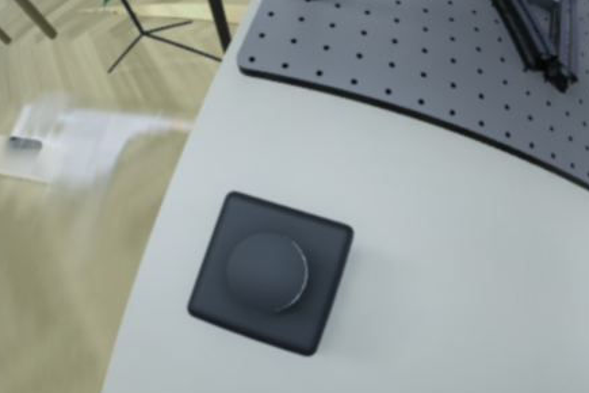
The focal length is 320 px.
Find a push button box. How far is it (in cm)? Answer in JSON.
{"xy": [271, 269], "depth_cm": 14.8}
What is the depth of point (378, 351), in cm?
20.6
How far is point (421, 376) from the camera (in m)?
0.195
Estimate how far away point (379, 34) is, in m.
0.258
